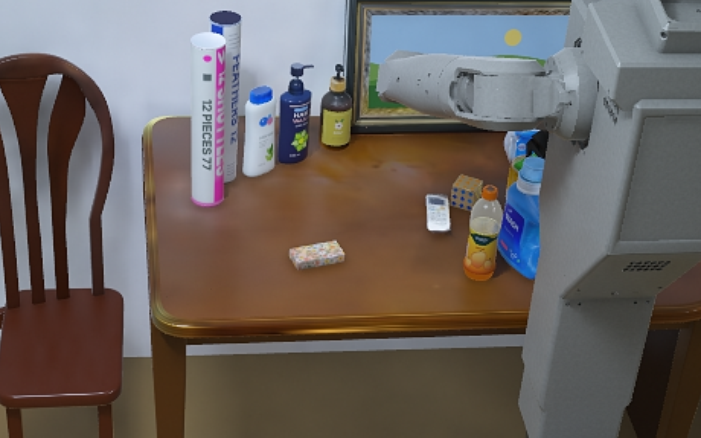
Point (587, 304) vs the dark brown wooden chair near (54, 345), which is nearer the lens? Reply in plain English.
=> Between point (587, 304) and the dark brown wooden chair near (54, 345), the one closer to the camera is point (587, 304).
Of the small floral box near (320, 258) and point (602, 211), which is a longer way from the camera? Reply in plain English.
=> In terms of distance to the camera, between the small floral box near (320, 258) and point (602, 211) the larger belongs to the small floral box near (320, 258).
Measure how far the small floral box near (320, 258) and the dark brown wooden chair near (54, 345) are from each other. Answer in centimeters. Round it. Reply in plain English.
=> Measured in 3D, the distance from the small floral box near (320, 258) to the dark brown wooden chair near (54, 345) is 75 cm.
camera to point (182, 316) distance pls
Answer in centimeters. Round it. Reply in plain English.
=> Looking through the camera, point (182, 316) is about 267 cm away.
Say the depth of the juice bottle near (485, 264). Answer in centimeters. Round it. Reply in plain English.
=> The estimated depth of the juice bottle near (485, 264) from the camera is 280 cm.
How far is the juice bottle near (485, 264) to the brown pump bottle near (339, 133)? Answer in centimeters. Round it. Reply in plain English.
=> The estimated distance from the brown pump bottle near (339, 133) to the juice bottle near (485, 264) is 57 cm.
